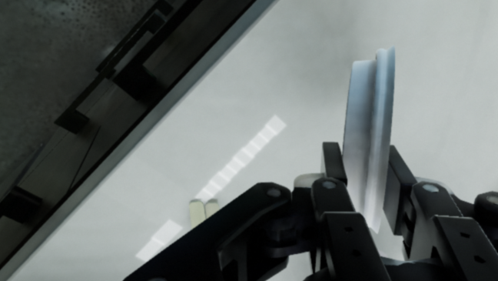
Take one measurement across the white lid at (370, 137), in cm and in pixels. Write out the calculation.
Real span ≈ 2.0 cm
Opposite edges: (343, 135), (390, 140)
Apparent span = √((390 − 343)² + (140 − 135)²) = 47 px
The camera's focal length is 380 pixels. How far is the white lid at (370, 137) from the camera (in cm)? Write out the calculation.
Depth = focal length × real span / apparent span = 380 × 2.0 / 47 = 16.2 cm
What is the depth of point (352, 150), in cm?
15.7
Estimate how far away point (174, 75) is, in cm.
29.1
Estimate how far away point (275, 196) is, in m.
0.117
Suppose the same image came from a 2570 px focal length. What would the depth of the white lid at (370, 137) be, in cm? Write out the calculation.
Depth = focal length × real span / apparent span = 2570 × 2.0 / 47 = 109.4 cm
